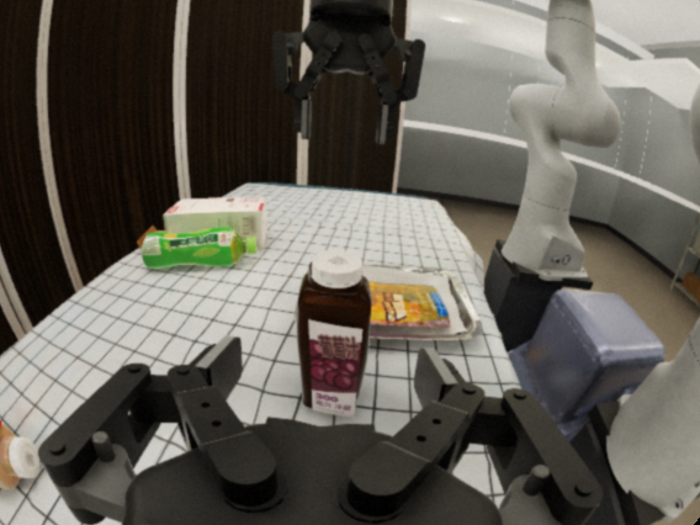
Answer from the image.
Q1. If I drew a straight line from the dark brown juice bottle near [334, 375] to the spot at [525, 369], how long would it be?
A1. I'd say 48.0 centimeters.

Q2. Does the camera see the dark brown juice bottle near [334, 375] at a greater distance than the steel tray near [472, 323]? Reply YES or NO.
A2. NO

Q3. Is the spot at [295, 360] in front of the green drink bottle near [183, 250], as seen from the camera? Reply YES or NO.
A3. YES

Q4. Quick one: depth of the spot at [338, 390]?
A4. 26.0 centimeters, roughly.

